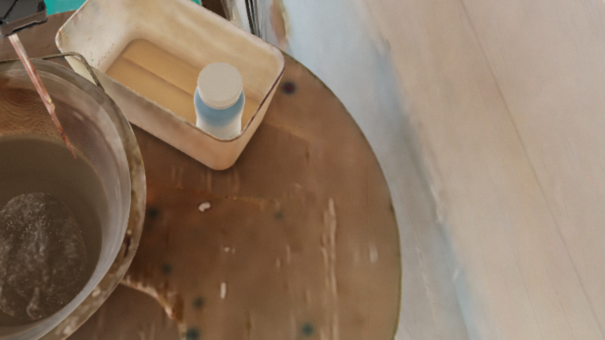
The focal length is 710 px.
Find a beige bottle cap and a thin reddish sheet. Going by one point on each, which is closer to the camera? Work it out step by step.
Beige bottle cap: pixel (211, 82), depth ≈ 66.0 cm
Thin reddish sheet: pixel (16, 45), depth ≈ 46.5 cm
Compare the depths: 46.5 < 66.0
Answer: thin reddish sheet
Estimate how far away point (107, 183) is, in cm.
66.3
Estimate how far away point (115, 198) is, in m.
0.65
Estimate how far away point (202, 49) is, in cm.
77.7
